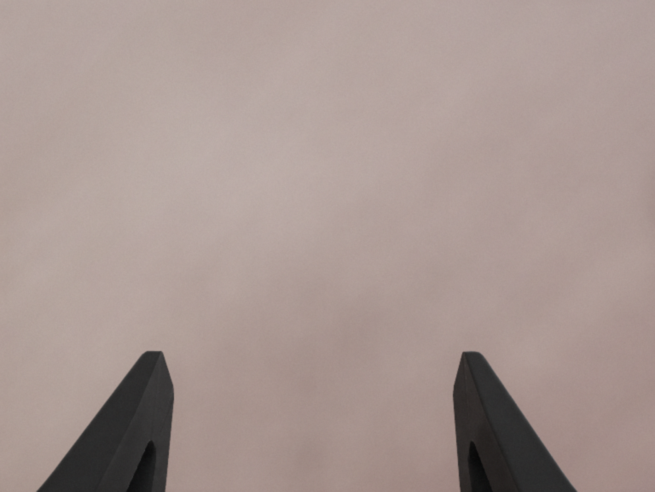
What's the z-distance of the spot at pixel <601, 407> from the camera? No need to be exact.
~21 cm
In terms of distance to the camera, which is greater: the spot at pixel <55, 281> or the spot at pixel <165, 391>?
the spot at pixel <55, 281>
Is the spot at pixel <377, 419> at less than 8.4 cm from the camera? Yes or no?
no
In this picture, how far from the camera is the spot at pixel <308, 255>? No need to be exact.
~20 cm
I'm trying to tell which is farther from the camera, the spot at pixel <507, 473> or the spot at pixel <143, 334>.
the spot at pixel <143, 334>
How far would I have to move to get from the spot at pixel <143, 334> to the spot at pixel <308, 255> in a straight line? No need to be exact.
~6 cm
